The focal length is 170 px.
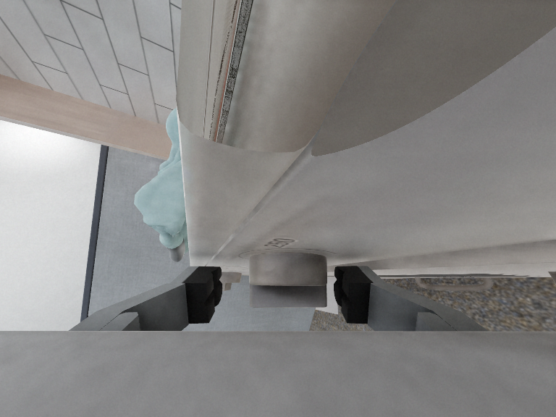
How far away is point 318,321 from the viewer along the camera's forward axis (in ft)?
2.371

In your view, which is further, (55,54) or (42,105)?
(42,105)

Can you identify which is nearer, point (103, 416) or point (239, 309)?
point (103, 416)

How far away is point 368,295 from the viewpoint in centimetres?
6.8

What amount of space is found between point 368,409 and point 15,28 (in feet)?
1.475

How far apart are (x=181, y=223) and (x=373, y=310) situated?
10.0 centimetres

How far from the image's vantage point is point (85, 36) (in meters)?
0.214

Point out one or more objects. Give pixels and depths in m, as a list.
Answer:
- stove knob (273, 275): 0.066 m

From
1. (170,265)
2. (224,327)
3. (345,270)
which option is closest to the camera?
(345,270)

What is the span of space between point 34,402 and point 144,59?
34.8 centimetres

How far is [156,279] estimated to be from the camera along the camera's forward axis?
492mm

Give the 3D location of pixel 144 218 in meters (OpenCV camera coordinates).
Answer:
(-0.072, 0.005, 0.093)

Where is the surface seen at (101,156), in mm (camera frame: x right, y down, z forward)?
(-412, -121, 400)

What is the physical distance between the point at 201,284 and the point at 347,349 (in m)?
0.057

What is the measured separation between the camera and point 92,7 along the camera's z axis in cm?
19.1

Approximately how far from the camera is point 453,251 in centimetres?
6.6

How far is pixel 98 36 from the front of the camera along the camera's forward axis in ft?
0.700

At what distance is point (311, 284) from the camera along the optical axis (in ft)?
0.217
